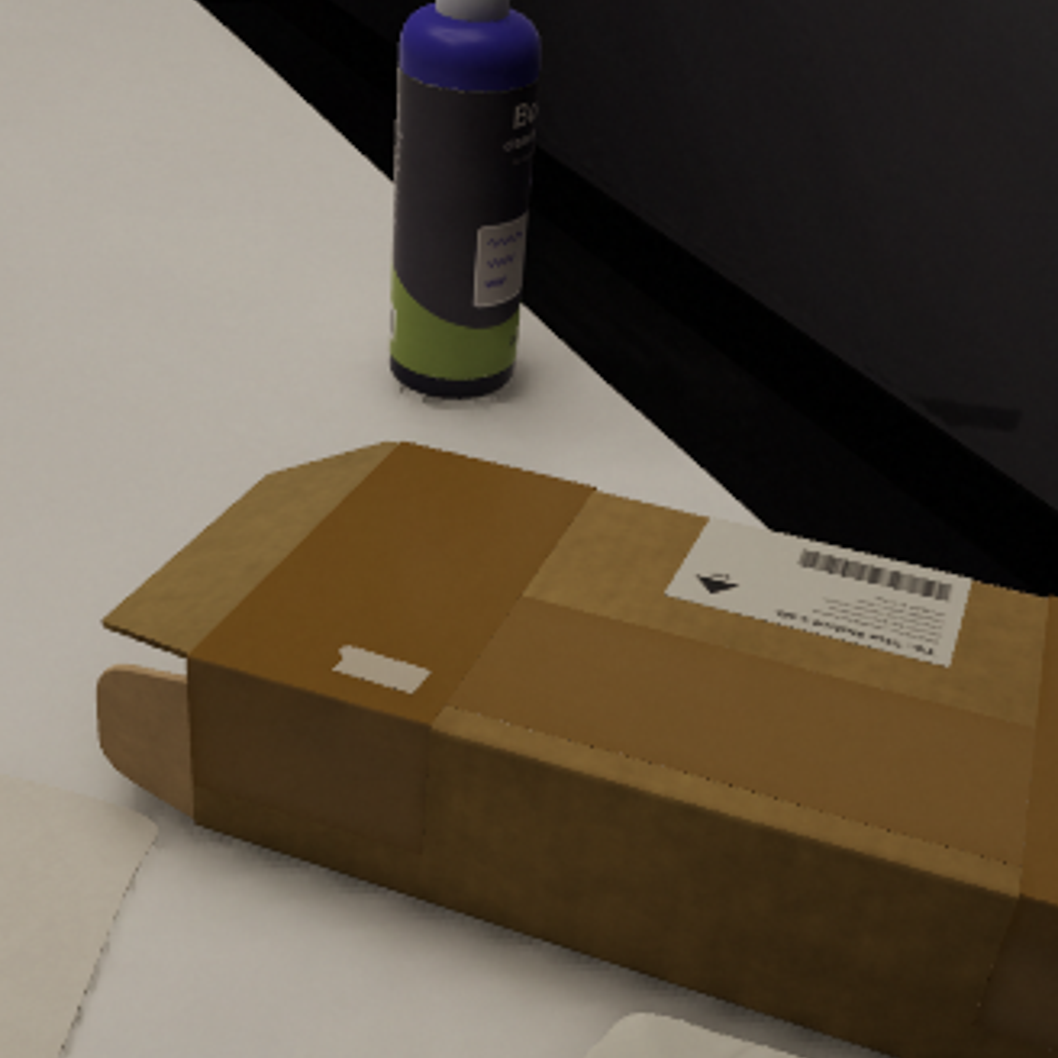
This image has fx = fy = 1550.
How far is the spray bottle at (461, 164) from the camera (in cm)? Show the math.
Actual size ≈ 13.9 cm
Endpoints: (445, 399), (472, 22)
Size in the image = √((472 - 445)² + (399 - 22)²) = 378 px
Distance from the camera = focal length · actual size / size in the image = 1550 · 13.9 / 378 = 57.0 cm
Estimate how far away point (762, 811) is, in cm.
33.2
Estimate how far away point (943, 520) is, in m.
1.885
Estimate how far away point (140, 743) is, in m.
0.387
